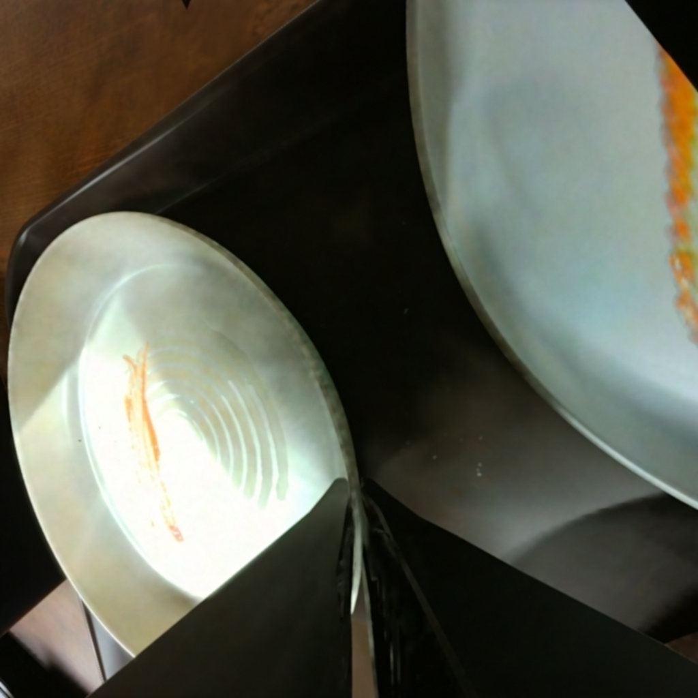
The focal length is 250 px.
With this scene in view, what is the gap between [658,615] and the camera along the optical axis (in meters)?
0.066

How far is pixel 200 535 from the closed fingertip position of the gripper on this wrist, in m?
0.088

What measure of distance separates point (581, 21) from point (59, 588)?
386mm

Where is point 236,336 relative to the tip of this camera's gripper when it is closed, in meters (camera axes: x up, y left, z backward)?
(0.054, 0.045, -0.013)

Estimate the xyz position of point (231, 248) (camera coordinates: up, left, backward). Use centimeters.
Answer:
(3.9, 4.6, -9.8)

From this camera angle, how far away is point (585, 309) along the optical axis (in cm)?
5.8

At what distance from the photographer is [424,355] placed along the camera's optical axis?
0.078 meters

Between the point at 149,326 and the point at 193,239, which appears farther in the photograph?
the point at 149,326

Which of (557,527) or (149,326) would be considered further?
(149,326)

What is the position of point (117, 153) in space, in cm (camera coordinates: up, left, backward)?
(7.1, 8.4, -9.2)

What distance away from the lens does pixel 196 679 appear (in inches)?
0.77

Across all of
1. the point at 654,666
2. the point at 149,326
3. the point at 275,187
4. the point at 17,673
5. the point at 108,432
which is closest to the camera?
the point at 654,666

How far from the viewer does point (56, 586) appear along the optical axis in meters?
0.168

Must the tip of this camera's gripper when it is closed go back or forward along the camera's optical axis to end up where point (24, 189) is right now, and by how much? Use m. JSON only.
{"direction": "forward", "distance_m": 0.064}

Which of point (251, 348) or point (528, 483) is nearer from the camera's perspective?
point (528, 483)

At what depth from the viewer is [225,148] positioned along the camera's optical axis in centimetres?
8.8

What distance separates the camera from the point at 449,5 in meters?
0.048

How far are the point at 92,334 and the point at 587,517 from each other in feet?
0.695

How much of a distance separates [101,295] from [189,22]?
0.117 m

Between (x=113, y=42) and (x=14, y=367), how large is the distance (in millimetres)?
156

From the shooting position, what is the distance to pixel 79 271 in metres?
0.110

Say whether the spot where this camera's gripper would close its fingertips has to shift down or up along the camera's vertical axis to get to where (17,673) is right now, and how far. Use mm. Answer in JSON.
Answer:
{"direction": "down", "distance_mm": 232}

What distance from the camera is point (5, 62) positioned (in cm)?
13.9

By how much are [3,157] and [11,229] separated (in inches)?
1.60

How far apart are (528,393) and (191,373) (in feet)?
0.401

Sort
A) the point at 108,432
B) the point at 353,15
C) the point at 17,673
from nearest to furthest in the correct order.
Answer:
the point at 353,15 < the point at 108,432 < the point at 17,673

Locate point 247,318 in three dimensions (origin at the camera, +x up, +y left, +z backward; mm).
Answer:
(11, 38, -94)
